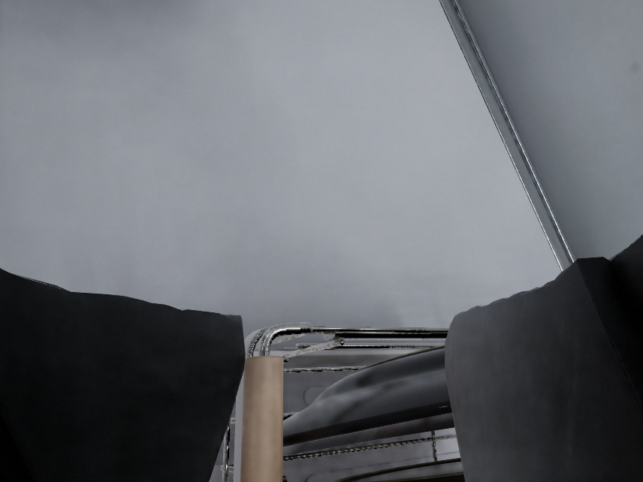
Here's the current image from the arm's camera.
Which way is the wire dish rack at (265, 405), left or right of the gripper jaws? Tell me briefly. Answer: Left for the wire dish rack at (265, 405).
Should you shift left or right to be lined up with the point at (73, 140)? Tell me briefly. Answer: Looks like left.
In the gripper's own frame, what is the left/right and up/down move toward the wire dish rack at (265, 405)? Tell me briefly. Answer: Go 0.035 metres left and 0.085 metres down.
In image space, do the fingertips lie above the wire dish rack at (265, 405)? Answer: Yes.
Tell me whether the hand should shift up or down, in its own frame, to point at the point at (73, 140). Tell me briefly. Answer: You'd move down.
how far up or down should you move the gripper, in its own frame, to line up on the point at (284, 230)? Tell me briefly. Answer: Move the gripper 0.152 metres down.
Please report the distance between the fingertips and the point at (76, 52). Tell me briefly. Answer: It measures 0.372 metres.
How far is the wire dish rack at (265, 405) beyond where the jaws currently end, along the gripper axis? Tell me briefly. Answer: Close to 0.054 metres.
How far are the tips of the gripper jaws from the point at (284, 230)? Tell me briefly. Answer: 0.339 metres.
